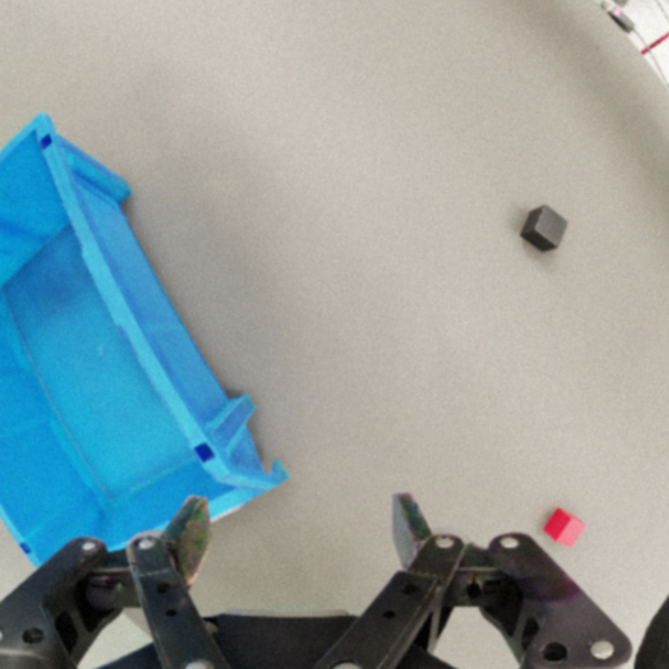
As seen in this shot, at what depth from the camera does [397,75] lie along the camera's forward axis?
378 millimetres

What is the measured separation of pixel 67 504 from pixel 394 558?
0.38 meters

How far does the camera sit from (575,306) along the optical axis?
0.40 metres

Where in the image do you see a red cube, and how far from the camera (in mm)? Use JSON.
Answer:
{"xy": [555, 526], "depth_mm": 392}

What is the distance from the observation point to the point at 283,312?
38.6 cm

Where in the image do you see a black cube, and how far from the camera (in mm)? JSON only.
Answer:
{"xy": [535, 231], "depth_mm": 359}

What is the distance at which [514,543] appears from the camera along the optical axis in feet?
0.29

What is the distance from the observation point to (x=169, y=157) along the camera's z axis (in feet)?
1.22

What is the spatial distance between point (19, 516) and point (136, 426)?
6.60 inches

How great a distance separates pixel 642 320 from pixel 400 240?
35.4cm

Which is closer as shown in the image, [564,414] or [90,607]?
[90,607]

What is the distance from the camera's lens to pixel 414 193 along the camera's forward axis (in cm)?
38.5

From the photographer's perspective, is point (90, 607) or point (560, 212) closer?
point (90, 607)

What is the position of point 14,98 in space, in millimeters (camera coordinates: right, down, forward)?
(-473, -353, 355)

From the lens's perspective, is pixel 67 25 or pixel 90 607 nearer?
pixel 90 607

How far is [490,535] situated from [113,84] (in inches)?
29.23

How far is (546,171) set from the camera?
389 mm

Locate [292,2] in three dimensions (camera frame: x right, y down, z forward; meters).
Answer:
(-0.049, -0.429, 0.367)

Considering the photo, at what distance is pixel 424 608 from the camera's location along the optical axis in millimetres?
67
